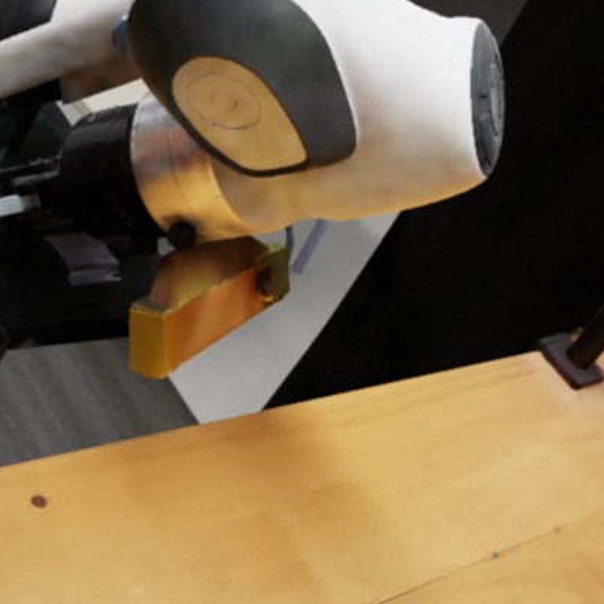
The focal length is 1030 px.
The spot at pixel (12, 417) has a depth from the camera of 67.2 inches.
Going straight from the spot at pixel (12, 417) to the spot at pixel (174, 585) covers 49.6 inches.
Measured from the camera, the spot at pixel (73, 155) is 21.3 inches away.
